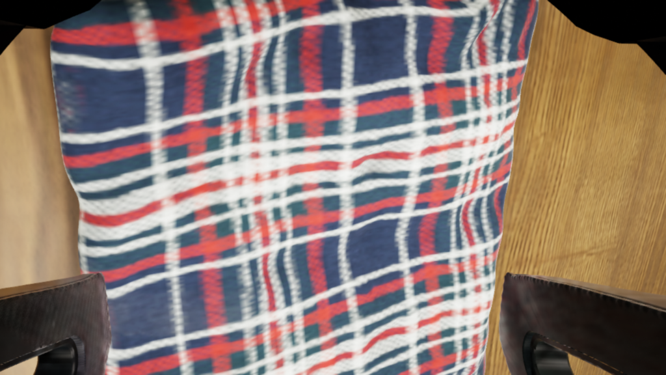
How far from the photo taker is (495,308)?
32.0 centimetres

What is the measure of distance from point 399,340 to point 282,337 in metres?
0.05

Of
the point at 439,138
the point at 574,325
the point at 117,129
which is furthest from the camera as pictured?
the point at 439,138

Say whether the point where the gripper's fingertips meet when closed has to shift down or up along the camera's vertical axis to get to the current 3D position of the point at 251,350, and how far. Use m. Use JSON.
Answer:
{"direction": "down", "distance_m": 0.032}

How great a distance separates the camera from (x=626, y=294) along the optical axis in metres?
0.07

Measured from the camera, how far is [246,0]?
158 mm

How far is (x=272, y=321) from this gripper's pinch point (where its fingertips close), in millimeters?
91

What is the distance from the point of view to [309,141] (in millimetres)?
185

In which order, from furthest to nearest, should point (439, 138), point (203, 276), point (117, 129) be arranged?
point (439, 138)
point (203, 276)
point (117, 129)

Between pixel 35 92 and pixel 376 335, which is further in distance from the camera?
pixel 376 335

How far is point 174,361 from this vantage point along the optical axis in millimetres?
185

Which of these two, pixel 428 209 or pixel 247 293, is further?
pixel 428 209

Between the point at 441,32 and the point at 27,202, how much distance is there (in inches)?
5.76

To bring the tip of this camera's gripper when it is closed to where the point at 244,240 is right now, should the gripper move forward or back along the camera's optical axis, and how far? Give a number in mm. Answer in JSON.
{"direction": "forward", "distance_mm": 79}

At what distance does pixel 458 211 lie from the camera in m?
0.23

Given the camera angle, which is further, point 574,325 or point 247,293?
point 247,293

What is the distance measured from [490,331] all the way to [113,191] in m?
0.24

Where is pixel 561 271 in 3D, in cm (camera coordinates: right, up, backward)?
(13.8, -5.1, -34.3)

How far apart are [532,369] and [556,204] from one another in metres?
0.25

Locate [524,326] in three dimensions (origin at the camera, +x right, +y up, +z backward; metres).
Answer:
(0.031, -0.022, -0.092)

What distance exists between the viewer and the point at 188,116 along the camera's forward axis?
167mm

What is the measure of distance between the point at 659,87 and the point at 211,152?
0.933ft

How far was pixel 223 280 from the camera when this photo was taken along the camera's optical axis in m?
0.18

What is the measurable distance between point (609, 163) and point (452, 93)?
0.18m

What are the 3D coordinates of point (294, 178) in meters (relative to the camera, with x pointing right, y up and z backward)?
(-0.013, 0.003, -0.192)

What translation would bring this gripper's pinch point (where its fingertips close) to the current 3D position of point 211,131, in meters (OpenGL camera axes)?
(-0.032, 0.039, -0.068)

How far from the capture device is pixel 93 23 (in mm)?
145
